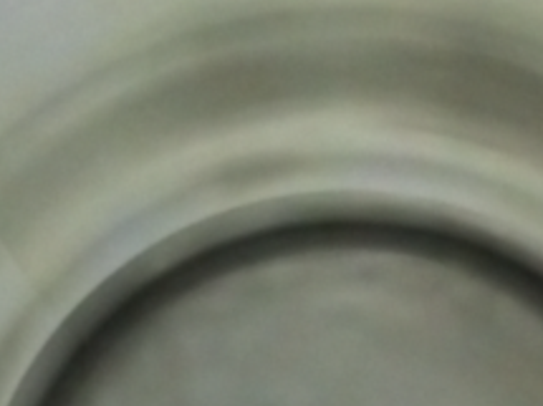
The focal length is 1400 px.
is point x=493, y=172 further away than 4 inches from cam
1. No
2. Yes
2
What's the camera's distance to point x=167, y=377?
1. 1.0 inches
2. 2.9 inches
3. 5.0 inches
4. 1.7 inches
3
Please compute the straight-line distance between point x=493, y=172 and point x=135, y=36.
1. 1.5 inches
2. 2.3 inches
1
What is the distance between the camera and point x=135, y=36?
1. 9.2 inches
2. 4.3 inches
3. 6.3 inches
2
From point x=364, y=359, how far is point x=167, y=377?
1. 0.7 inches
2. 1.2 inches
1
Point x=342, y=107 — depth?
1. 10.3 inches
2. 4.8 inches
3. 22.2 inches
2
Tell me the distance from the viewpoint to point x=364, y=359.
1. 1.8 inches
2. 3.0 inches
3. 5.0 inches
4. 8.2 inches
3
